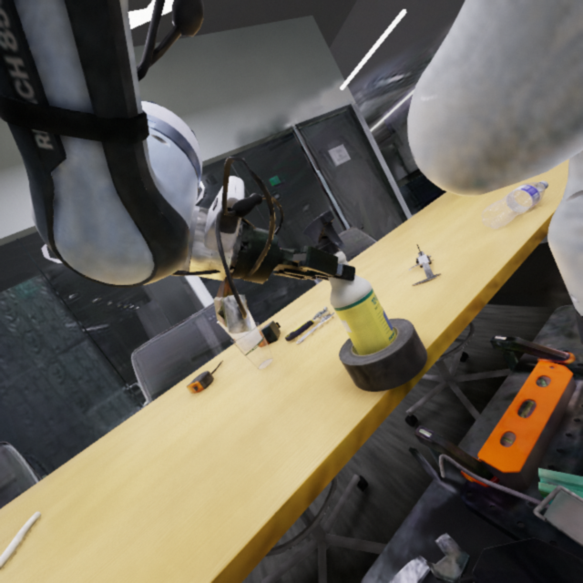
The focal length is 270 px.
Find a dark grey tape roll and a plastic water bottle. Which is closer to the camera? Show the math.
Dark grey tape roll: pixel (382, 364), depth ≈ 38.2 cm
Plastic water bottle: pixel (520, 199), depth ≈ 71.4 cm
Depths: 38.2 < 71.4
Closer to the camera: dark grey tape roll
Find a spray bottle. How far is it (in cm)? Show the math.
Position in the image: (347, 296)
Opposite edges: (340, 321), (378, 301)
Span in pixels = √((378 - 340)² + (321 - 301)²) = 43 px
Real span ≈ 6.5 cm
Depth = focal length · real span / span in pixels = 270 · 6.5 / 43 = 40.8 cm
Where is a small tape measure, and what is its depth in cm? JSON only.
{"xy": [203, 383], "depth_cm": 84.2}
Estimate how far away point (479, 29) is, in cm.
14.9
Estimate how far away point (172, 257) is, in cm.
21.1
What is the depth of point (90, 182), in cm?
15.8
